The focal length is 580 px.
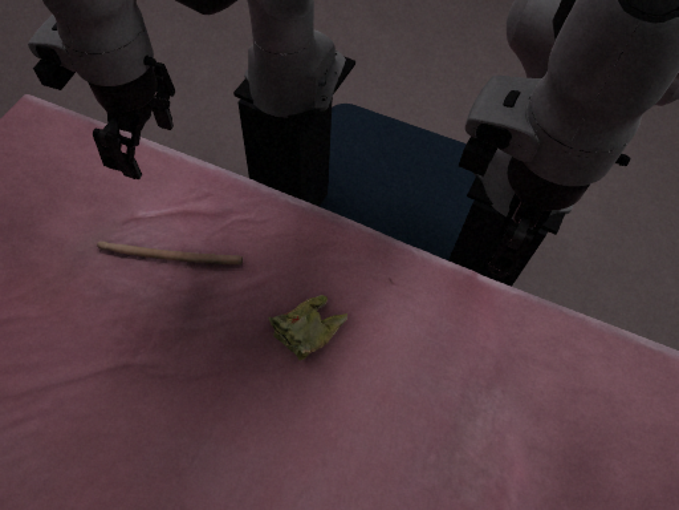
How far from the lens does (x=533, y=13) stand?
74.8 centimetres

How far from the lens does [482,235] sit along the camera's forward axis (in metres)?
1.107

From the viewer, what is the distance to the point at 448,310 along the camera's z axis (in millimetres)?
937

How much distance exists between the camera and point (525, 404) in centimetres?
86.6

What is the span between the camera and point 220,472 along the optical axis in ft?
2.620

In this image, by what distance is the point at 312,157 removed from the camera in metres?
1.265

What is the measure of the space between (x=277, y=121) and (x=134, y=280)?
0.418m

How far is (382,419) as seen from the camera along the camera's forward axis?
2.772 ft

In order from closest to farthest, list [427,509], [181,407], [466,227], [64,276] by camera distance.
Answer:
[427,509]
[181,407]
[64,276]
[466,227]

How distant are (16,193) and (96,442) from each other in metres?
0.479

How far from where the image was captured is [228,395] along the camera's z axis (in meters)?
0.852

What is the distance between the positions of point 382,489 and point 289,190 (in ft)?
2.364

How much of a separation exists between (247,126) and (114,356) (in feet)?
1.803

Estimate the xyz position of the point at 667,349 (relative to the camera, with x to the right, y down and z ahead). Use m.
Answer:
(0.524, 0.151, 0.920)

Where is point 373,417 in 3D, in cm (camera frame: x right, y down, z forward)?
(5.0, 23.8, 84.5)

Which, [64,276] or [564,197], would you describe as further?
[64,276]

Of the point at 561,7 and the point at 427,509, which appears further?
the point at 427,509
